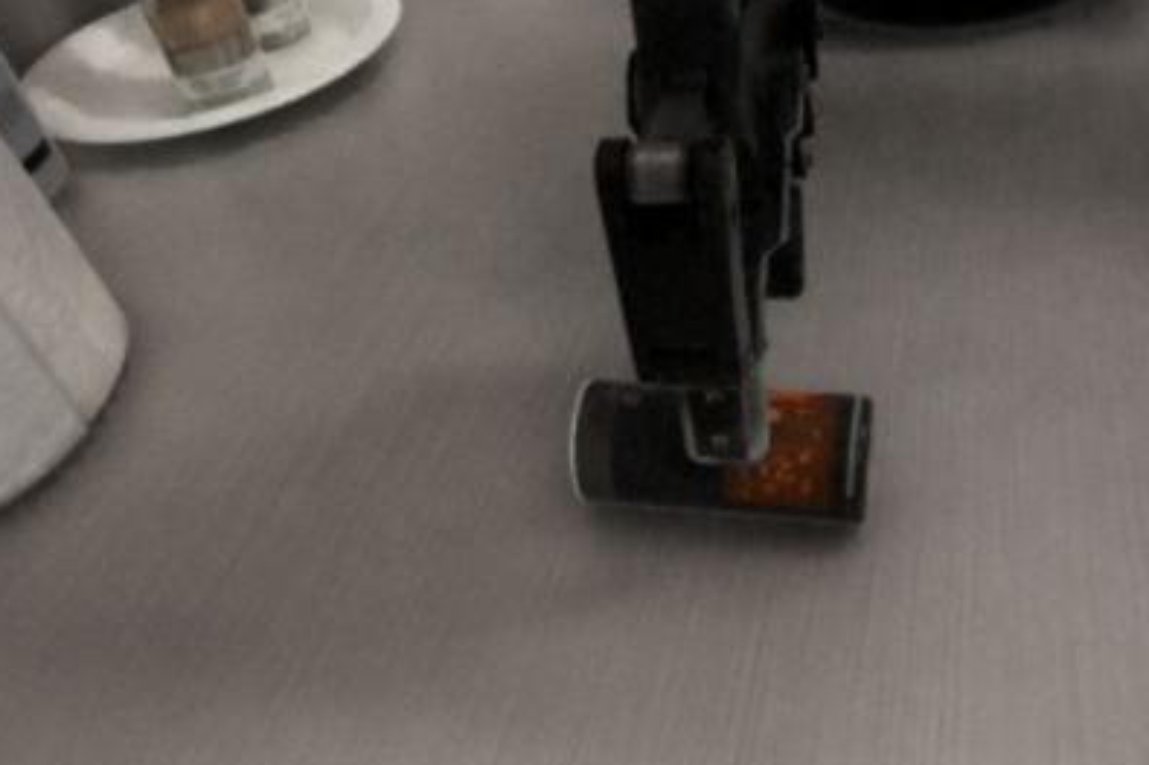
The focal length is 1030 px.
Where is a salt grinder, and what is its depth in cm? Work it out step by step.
Pixel: (205, 30)
Edge pixels: (163, 52), (247, 18)
Size in the image = √((247 − 163)² + (52 − 18)²) = 91 px
Actual size ≈ 4.8 cm
Depth = focal length × actual size / size in the image = 1030 × 4.8 / 91 = 54.3 cm
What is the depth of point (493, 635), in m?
0.313
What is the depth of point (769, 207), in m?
0.229
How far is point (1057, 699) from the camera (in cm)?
27.7
